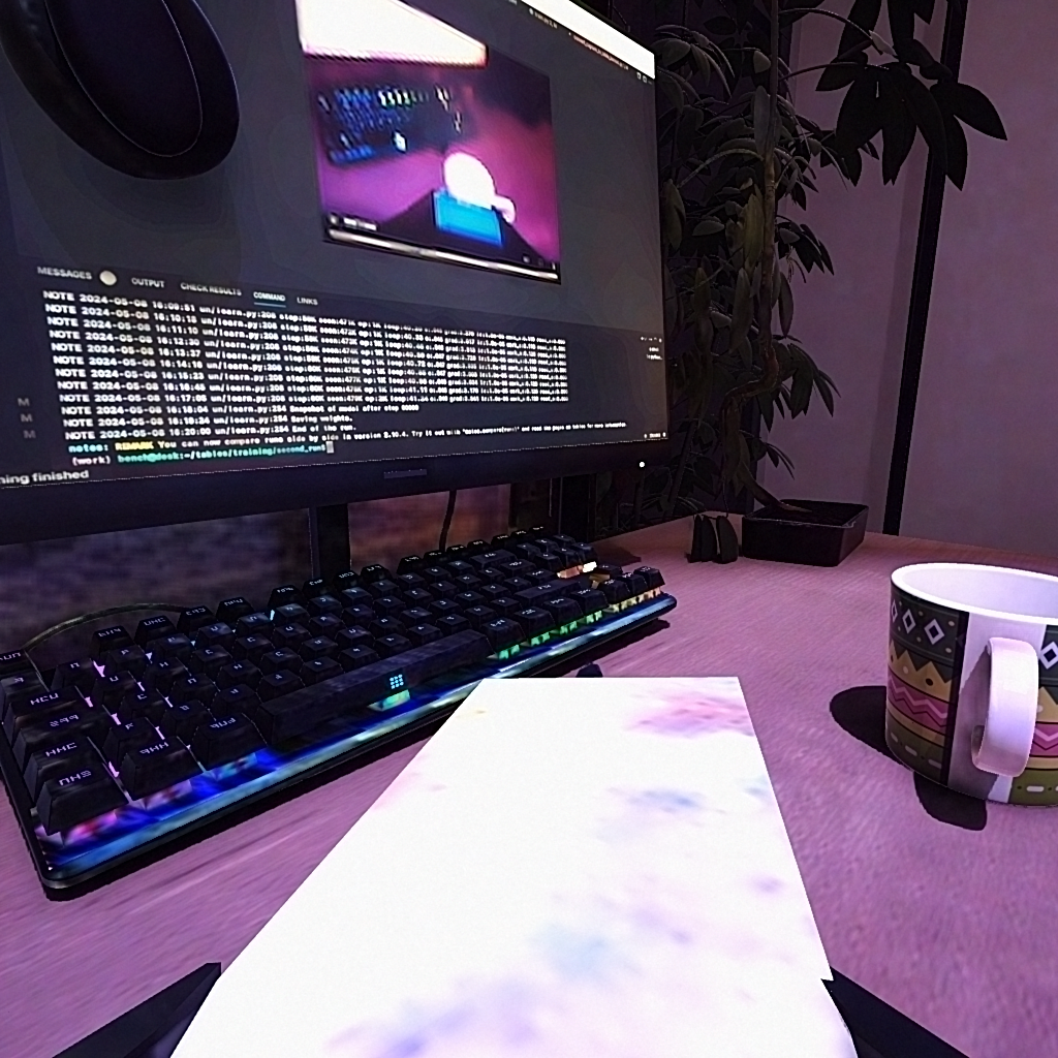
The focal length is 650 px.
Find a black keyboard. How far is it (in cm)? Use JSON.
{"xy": [177, 753], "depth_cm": 23.1}
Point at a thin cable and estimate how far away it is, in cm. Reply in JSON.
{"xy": [81, 620], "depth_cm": 33.0}
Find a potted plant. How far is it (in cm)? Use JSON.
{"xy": [768, 525], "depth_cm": 61.9}
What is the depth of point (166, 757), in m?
0.229
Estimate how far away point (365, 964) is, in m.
0.085
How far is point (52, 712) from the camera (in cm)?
25.0
